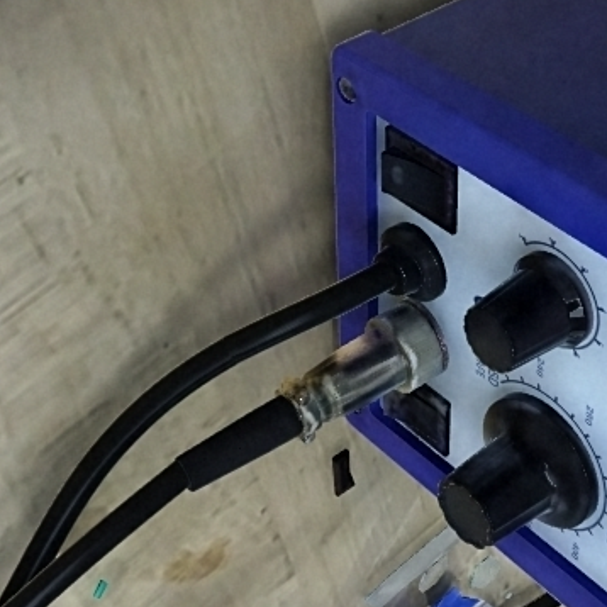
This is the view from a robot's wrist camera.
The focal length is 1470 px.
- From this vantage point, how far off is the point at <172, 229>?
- 28.0 centimeters
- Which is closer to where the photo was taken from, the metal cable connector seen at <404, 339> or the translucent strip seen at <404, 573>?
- the metal cable connector
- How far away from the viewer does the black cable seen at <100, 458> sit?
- 28.3 centimeters
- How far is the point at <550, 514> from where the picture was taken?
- 27.9 centimeters
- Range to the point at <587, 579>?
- 28.8 centimeters
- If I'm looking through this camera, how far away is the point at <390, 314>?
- 29.1 centimeters
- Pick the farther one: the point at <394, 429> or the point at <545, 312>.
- the point at <394, 429>
